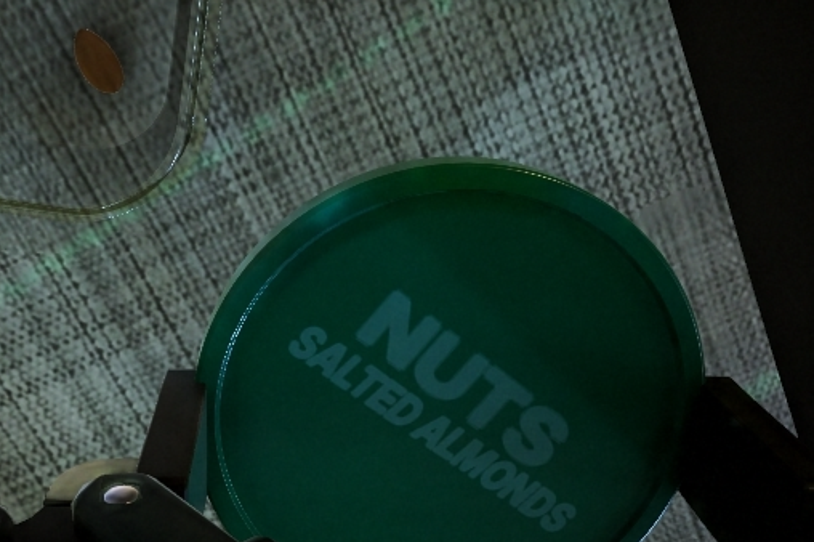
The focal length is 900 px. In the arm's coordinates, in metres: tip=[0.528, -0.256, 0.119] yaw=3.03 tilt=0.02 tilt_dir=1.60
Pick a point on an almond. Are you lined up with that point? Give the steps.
Almond: pixel (92, 60)
Where the gripper would land: (385, 263)
Error right in the picture ≈ -0.073 m
Error up in the picture ≈ 0.051 m
Picture right, in the arm's axes = (cos(yaw), sin(yaw)) = (cos(3.03), sin(3.03)) = (-0.994, 0.111)
Picture up, in the arm's axes = (-sin(yaw), cos(yaw)) = (-0.111, -0.994)
Move = error right * picture right + error up * picture up = -0.073 * (-0.994, 0.111) + 0.051 * (-0.111, -0.994) = (0.067, -0.059) m
Target = tip + move = (0.528, -0.256) + (0.067, -0.059) = (0.595, -0.315) m
Distance to move = sqrt(0.067^2 + (-0.059)^2) = 0.089 m
Lined up (within 0.02 m)? 0.089 >= 0.02, so no
